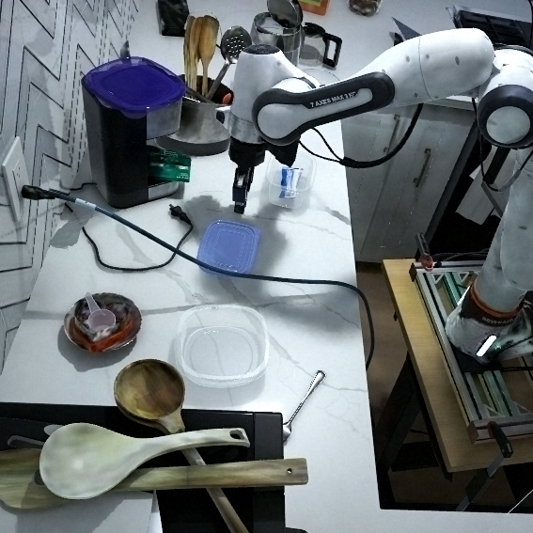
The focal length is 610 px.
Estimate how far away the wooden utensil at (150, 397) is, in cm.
62.7
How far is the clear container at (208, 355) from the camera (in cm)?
108.0
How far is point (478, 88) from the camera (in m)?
1.03
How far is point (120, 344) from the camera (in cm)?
107.5
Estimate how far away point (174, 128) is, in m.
1.26
